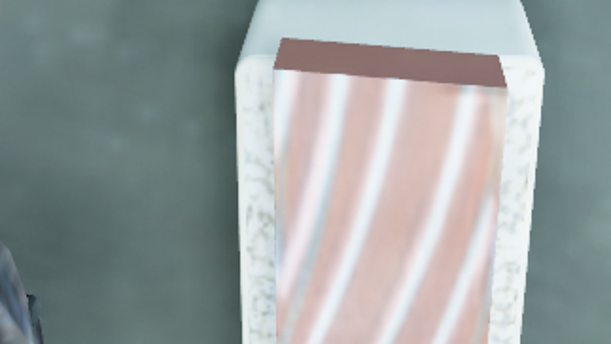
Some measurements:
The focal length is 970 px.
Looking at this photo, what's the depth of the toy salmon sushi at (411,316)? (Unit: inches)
4 in.
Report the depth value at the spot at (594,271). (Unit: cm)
15 cm.
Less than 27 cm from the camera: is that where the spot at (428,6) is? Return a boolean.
True
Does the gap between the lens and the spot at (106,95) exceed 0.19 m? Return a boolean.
False
